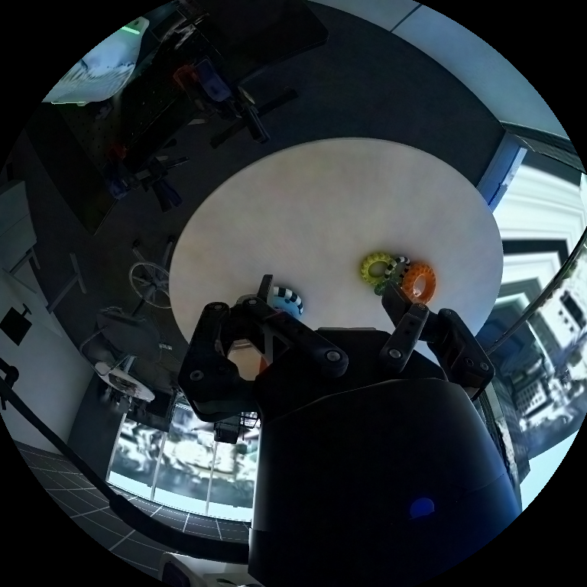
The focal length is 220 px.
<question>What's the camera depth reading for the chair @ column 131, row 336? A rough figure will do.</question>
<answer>Along the camera's viewing axis, the chair @ column 131, row 336 is 120 cm out.</answer>
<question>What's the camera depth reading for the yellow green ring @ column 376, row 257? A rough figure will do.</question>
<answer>Along the camera's viewing axis, the yellow green ring @ column 376, row 257 is 36 cm out.</answer>
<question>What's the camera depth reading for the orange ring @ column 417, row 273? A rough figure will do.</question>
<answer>Along the camera's viewing axis, the orange ring @ column 417, row 273 is 35 cm out.</answer>
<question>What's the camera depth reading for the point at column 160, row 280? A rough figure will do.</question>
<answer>Along the camera's viewing axis, the point at column 160, row 280 is 158 cm out.</answer>
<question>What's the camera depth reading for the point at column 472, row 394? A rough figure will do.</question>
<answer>Along the camera's viewing axis, the point at column 472, row 394 is 7 cm out.</answer>
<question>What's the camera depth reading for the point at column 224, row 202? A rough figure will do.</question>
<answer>Along the camera's viewing axis, the point at column 224, row 202 is 32 cm out.</answer>
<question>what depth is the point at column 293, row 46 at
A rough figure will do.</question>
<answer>In camera coordinates, the point at column 293, row 46 has a depth of 16 cm.</answer>
